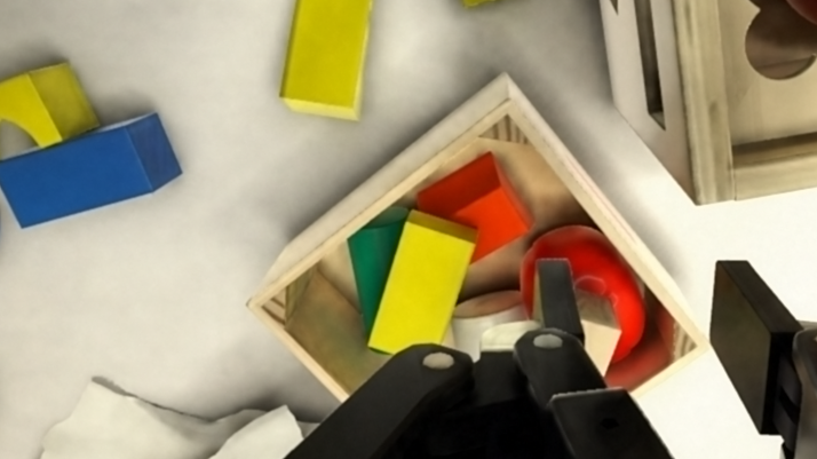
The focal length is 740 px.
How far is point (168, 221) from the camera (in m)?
0.343
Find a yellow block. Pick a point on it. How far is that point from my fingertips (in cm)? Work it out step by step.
Where the fingertips would meet: pixel (638, 297), depth ≈ 17.2 cm
Yellow block: pixel (437, 275), depth ≈ 30.0 cm
Forward = object depth − fingertip depth = 30.0 − 17.2 = 12.8 cm
Right of the fingertips ≈ -6.0 cm
Down from the fingertips ≈ 1.2 cm
Straight-line distance = √(forward² + right² + down²) = √(12.8² + (-6.0)² + 1.2²) = 14.2 cm
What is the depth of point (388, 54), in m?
0.324
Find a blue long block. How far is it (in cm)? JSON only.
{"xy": [117, 158], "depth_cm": 30.3}
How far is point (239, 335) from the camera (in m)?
0.360
